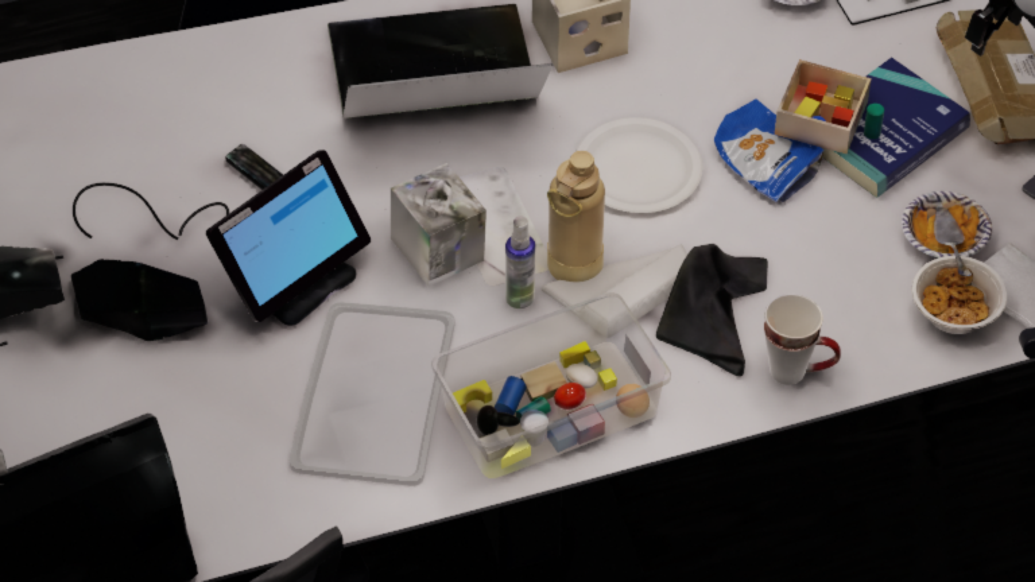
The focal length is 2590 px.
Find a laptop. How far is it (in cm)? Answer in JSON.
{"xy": [403, 74], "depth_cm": 461.5}
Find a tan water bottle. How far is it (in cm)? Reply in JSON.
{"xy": [580, 232], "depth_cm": 421.7}
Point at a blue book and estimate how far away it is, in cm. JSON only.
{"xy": [882, 163], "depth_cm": 444.2}
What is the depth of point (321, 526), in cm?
401.9
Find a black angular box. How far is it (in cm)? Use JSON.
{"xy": [157, 295], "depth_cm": 421.7}
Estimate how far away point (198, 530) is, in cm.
401.5
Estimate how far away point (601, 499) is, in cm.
496.5
